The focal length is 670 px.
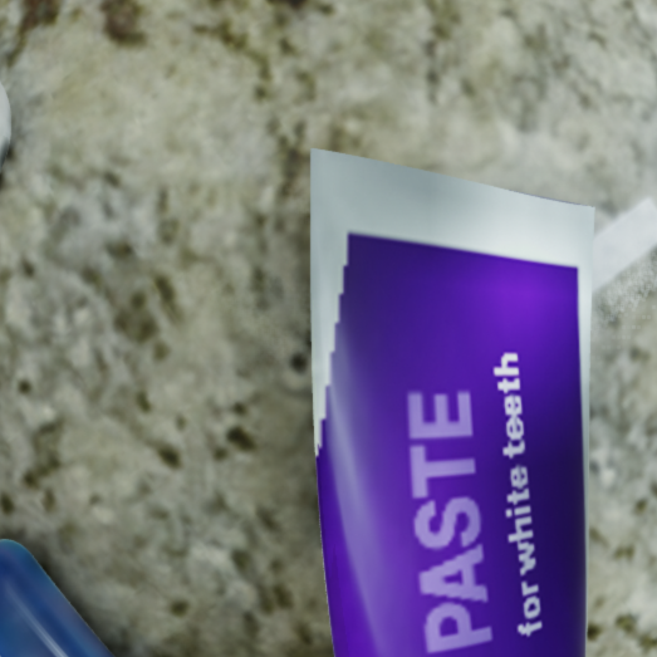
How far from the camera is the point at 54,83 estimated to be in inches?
5.16

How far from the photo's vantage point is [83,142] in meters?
0.131

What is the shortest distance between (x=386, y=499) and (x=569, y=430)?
0.032 meters

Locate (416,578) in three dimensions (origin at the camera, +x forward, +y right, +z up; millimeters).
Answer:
(80, 10, -31)

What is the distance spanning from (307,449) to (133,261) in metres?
0.050

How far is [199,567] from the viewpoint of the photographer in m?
0.133

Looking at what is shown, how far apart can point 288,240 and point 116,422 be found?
5.1 centimetres

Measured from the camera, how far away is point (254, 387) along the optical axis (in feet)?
0.430

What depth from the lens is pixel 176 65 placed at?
13.0cm

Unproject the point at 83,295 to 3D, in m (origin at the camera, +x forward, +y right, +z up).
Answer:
(0.132, -0.050, 0.006)

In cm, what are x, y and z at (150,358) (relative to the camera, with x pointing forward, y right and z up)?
(13.2, -3.6, -0.6)

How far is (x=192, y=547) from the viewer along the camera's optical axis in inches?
5.22

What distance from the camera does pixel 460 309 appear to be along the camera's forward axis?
8.8 centimetres

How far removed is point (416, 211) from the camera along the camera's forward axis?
0.286 ft

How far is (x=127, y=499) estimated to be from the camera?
0.435 ft
